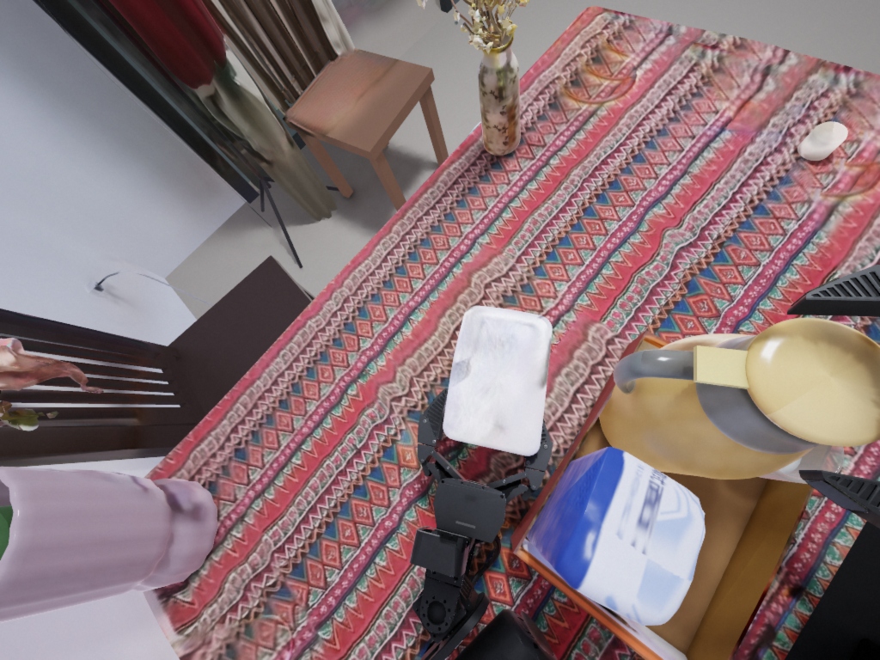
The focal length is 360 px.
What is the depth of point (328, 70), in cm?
132.4
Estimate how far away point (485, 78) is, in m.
0.55
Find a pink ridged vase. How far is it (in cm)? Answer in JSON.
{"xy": [90, 524], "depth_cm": 38.4}
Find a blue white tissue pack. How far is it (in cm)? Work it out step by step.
Position in the image: (614, 528)
Edge pixels: (587, 597), (661, 472)
Apparent size = sqrt((661 - 587)^2 + (597 - 472)^2) = 145 px
True size ≈ 11.4 cm
Depth = focal length * true size / apparent size = 360 * 11.4 / 145 = 28.3 cm
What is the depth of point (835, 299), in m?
0.23
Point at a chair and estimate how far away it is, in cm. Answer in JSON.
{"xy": [356, 113], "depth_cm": 122.3}
